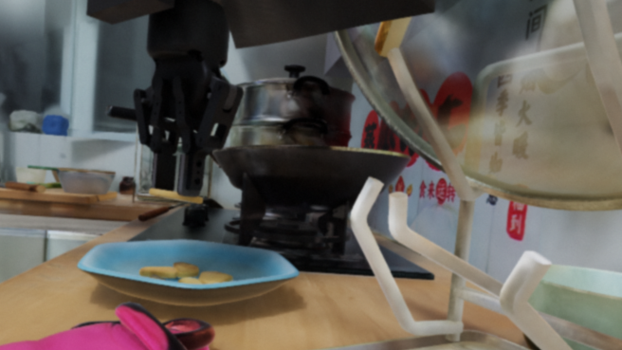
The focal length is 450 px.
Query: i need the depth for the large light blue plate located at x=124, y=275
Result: Approx. 33.9 cm
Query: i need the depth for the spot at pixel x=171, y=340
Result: Approx. 23.9 cm
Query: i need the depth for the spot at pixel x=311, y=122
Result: Approx. 98.4 cm
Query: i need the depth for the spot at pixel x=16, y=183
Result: Approx. 117.0 cm
